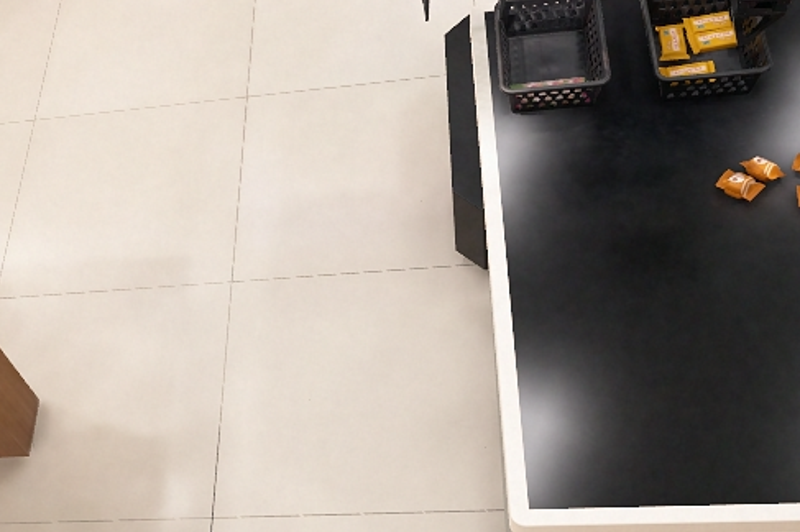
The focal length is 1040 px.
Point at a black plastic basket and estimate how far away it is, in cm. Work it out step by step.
Location: (572, 53)
Opposite edges: (497, 56), (607, 46)
Size in the image = √((607 - 497)² + (56 - 46)²) = 110 px
True size ≈ 15.5 cm
Distance = focal length × true size / size in the image = 1040 × 15.5 / 110 = 146.5 cm
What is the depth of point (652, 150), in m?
1.486
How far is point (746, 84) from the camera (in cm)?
147.8
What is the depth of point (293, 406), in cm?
232.8
